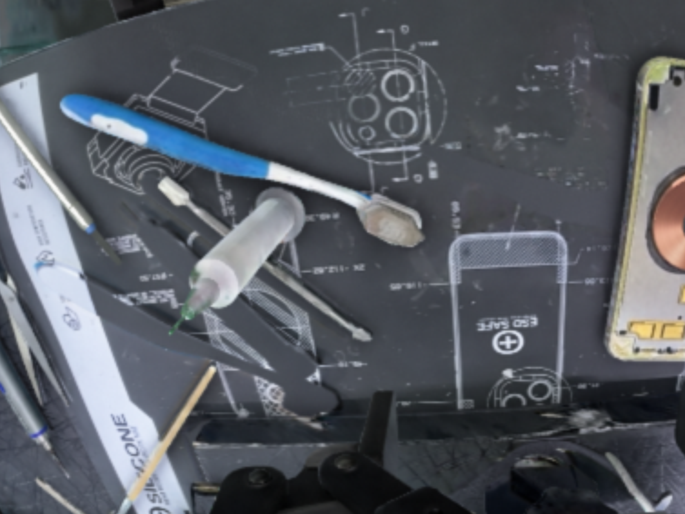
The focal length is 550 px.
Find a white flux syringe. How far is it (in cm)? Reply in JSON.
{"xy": [246, 257], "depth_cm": 18.5}
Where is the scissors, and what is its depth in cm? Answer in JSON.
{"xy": [15, 306], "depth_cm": 27.2}
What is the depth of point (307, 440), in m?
0.28
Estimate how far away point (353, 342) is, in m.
0.28
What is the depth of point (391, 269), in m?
0.26
